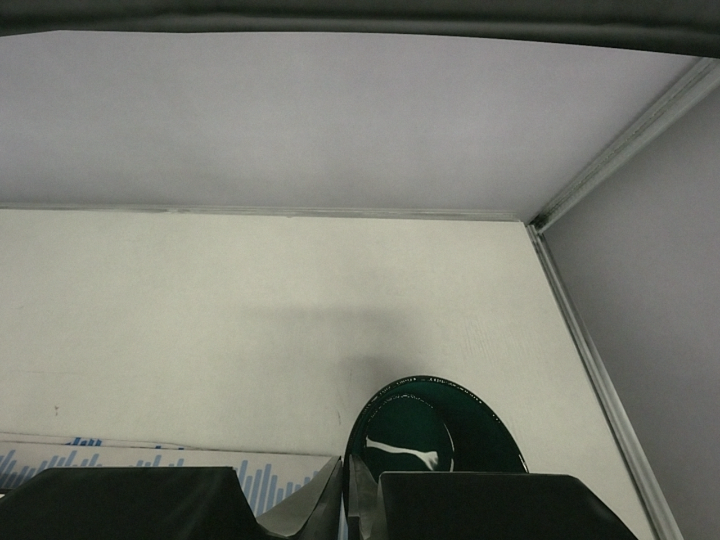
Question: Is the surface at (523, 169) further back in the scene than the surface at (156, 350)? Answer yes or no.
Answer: yes

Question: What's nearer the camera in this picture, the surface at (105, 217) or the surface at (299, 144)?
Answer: the surface at (299, 144)

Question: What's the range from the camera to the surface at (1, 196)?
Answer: 438mm

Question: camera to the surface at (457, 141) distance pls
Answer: 303mm

